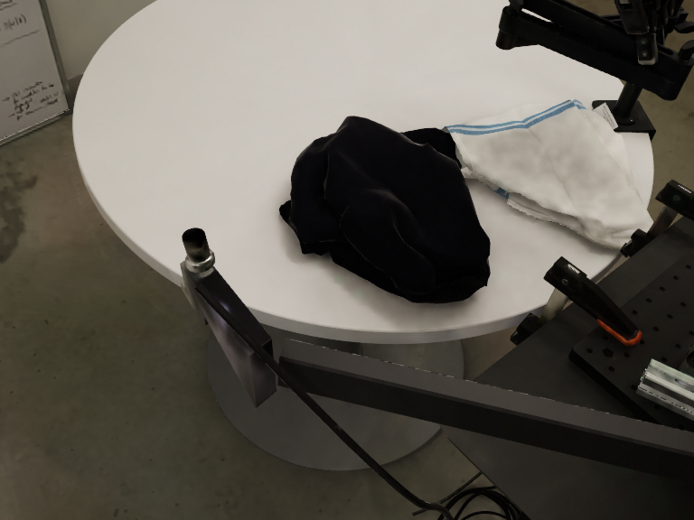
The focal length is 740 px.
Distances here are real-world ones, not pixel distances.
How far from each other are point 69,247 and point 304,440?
0.784m

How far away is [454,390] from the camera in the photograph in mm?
426

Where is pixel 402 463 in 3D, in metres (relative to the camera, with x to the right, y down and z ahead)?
(0.115, 0.420, 1.536)

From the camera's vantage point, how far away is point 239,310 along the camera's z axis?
0.463m

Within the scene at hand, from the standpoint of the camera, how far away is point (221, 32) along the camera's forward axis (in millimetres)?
1270

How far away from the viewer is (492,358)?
1.729 meters

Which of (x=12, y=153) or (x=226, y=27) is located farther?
(x=12, y=153)

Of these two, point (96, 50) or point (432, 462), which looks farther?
point (96, 50)

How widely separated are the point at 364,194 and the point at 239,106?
0.344 metres

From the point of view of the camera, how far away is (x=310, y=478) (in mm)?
1500

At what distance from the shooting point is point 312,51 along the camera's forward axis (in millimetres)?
1255

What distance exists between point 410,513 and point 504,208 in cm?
71.9

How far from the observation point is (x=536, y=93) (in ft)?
4.043

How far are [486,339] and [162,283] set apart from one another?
788 millimetres

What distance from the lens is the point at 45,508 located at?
1416mm

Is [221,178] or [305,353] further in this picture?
[221,178]

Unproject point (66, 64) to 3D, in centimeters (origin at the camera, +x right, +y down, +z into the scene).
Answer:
(-79.9, -55.7, 212.1)
